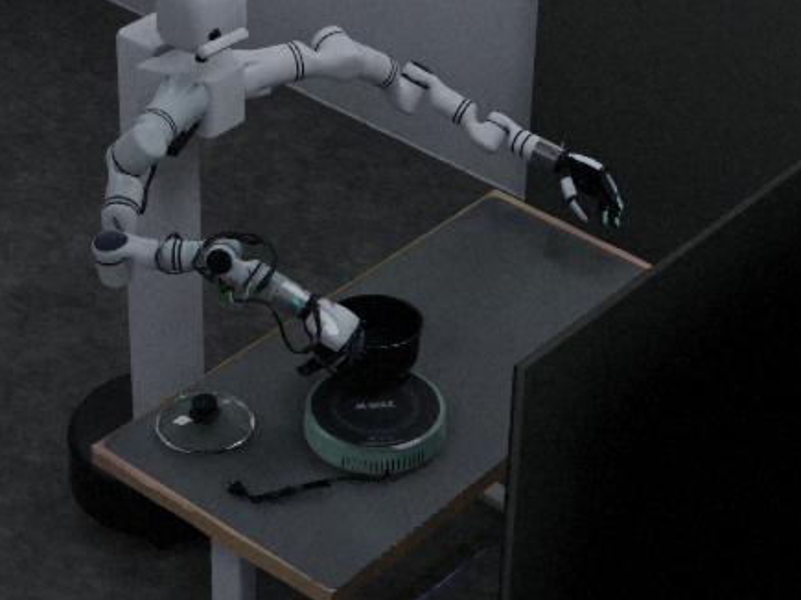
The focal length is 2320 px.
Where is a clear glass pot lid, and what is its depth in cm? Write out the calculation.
Pixel: (186, 420)
Edge pixels: (155, 423), (254, 423)
Span in pixels = 254 - 155 = 99 px
Actual span ≈ 19.1 cm
Distance = focal length · actual span / span in pixels = 2320 · 19.1 / 99 = 447.6 cm
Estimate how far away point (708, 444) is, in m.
3.16
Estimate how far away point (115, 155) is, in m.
4.49
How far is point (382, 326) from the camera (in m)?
4.61
